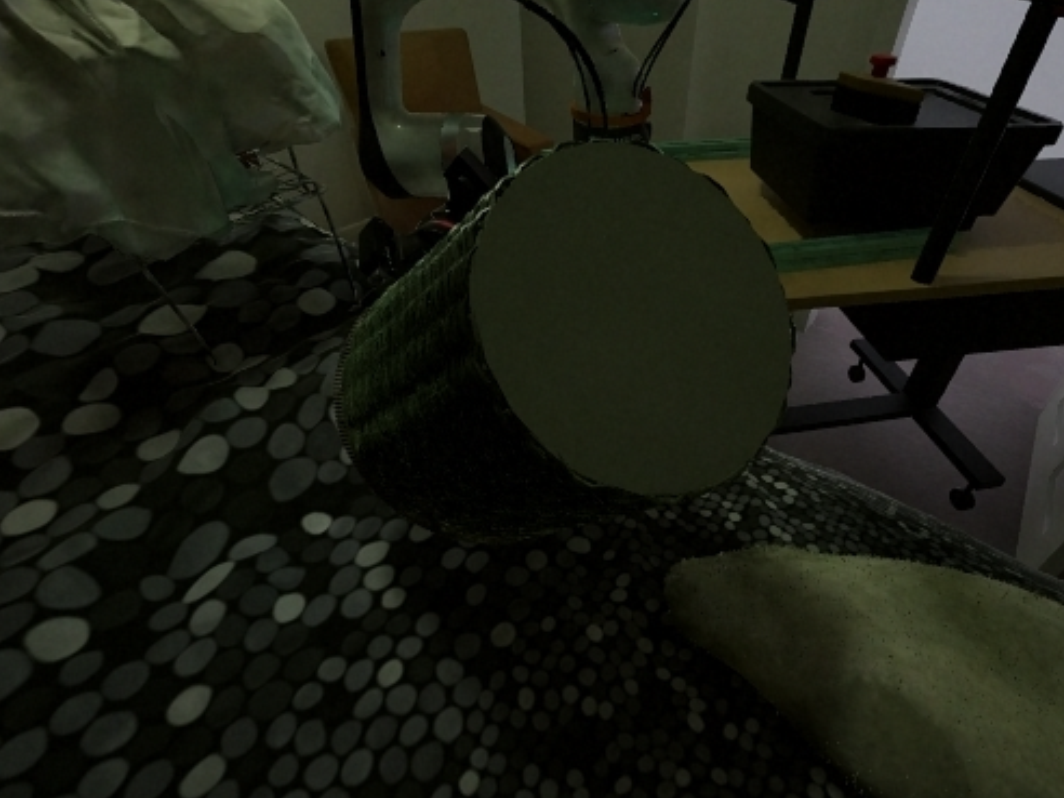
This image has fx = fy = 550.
Checking the white cloth at (107,78) against the wicker basket at (600,290), the one with less depth is the wicker basket.
Side to side, the width of the wicker basket at (600,290) is about 180 mm.
From the white cloth at (107,78) to the wicker basket at (600,290) it is 554 mm.
